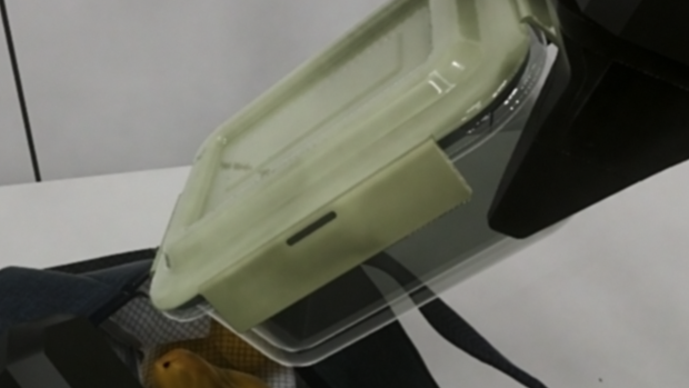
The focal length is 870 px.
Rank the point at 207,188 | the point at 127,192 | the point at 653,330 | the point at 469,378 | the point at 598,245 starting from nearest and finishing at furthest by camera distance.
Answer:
1. the point at 207,188
2. the point at 469,378
3. the point at 653,330
4. the point at 598,245
5. the point at 127,192

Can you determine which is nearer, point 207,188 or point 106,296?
point 207,188

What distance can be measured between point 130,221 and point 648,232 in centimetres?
39.3

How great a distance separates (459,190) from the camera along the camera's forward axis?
0.718 feet

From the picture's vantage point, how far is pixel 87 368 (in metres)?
0.188

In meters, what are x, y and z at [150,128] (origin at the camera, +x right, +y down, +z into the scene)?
(-0.163, -0.055, 0.719)

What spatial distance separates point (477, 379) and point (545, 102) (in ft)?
1.180

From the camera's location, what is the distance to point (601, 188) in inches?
8.56

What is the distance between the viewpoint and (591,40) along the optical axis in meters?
0.170

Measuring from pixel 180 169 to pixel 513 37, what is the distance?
1.784 feet

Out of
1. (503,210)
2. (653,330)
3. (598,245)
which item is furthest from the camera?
(598,245)

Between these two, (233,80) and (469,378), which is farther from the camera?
(233,80)

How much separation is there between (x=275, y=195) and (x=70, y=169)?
20.65 inches

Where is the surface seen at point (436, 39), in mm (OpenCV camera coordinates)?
(24, -41, 234)

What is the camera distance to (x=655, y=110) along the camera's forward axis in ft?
0.664

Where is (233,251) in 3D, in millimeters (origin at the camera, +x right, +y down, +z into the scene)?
(-32, 16, 246)

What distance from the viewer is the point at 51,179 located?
723 mm

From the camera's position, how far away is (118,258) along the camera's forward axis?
0.419 m

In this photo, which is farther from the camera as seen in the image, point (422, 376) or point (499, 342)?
point (499, 342)

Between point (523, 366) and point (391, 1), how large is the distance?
33.0 cm

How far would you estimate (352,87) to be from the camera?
0.261 m

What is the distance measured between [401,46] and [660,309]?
0.405 m

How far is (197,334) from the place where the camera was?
455 mm
